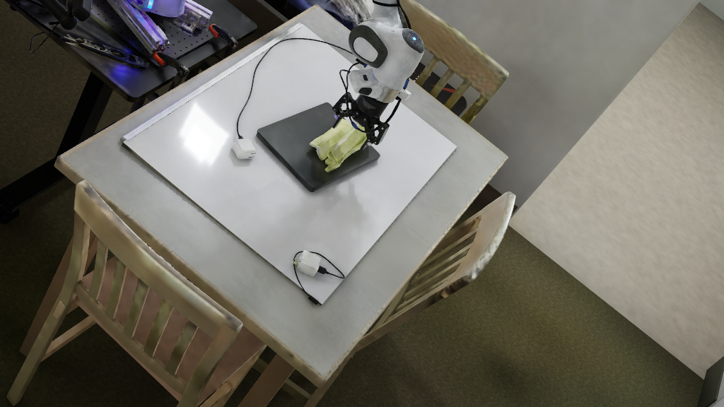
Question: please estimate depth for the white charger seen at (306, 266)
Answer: 232 cm from the camera.

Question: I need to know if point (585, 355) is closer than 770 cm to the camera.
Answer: yes

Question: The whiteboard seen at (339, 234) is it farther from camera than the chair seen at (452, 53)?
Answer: no

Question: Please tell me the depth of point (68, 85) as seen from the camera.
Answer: The depth is 353 cm.

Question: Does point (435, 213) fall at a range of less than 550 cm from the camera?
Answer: yes

